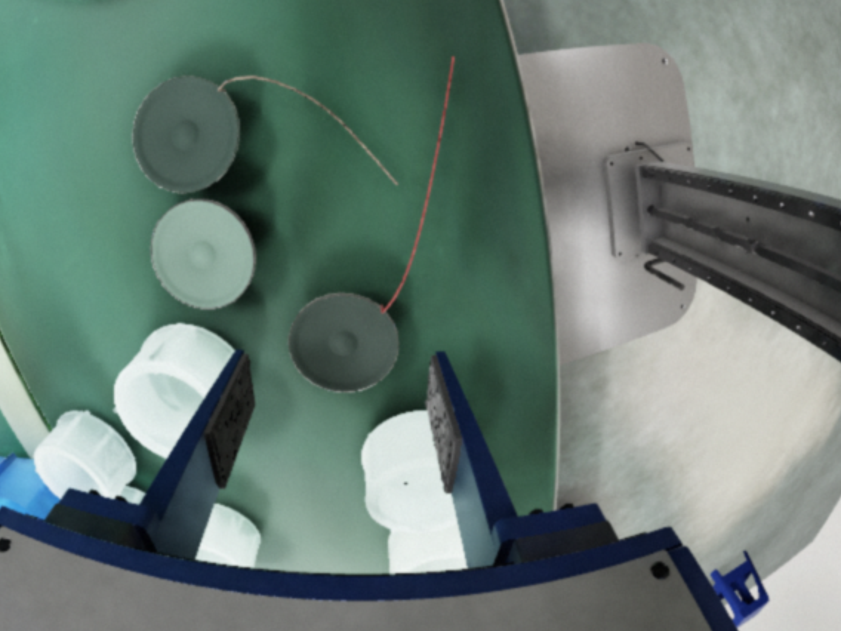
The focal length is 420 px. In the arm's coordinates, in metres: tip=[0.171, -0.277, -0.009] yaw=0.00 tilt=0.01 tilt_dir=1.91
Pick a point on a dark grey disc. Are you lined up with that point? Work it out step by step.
Dark grey disc: at (324, 338)
Spot straight below the gripper: (342, 345)
Offset right in the picture ≈ -0.008 m
Offset up in the picture ≈ 0.003 m
Picture right, in the arm's axes = (cos(yaw), sin(yaw)) = (cos(0.00), sin(0.00)) = (1.000, 0.000)
Picture up, in the arm's axes = (-sin(yaw), cos(yaw)) = (0.000, 1.000)
Move = offset right × picture right + offset up × picture up = -0.008 × (1.000, 0.000) + 0.003 × (0.000, 1.000) = (-0.008, 0.003) m
Target = tip + move = (0.171, -0.277) + (-0.008, 0.003) = (0.163, -0.274) m
Length of the move = √((-0.008)² + 0.003²) = 0.009 m
Lined up (within 0.02 m)? 0.009 < 0.02, so yes
